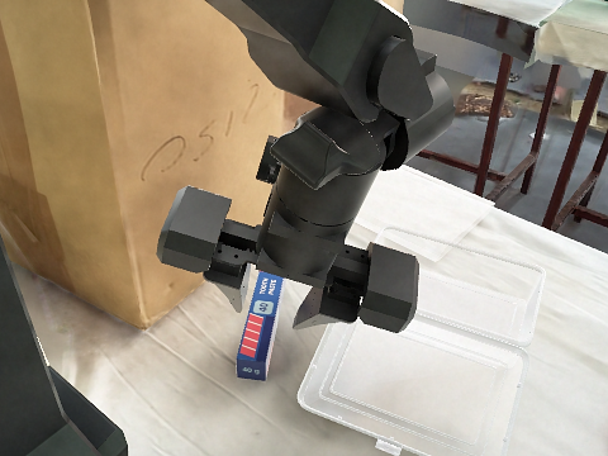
Depth comparison of the spot at (71, 4) and the spot at (9, 343): the farther is the spot at (71, 4).
Relative to the camera, the spot at (386, 31) sits at a depth of 31.3 centimetres.
The actual distance between the spot at (264, 373) and the spot at (240, 9) is close to 31.9 centimetres.
